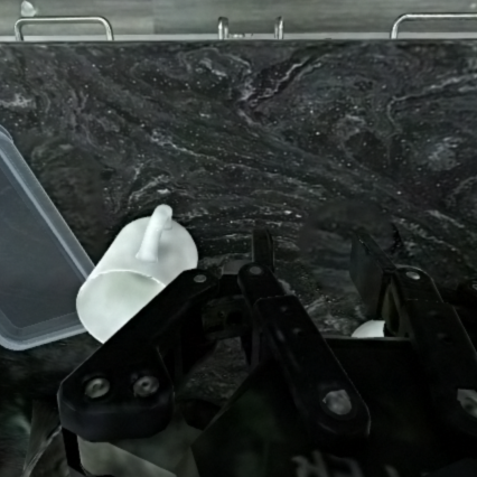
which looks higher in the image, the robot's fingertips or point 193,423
the robot's fingertips

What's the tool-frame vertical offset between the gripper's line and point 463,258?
down by 3.0 in

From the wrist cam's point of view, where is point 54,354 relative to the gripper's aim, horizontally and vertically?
left by 9.5 in; down by 8.7 in

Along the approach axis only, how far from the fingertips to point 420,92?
~5.2 in

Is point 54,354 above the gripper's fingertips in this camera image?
no

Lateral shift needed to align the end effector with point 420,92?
right by 4.0 in

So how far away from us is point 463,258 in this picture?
~13.1 in

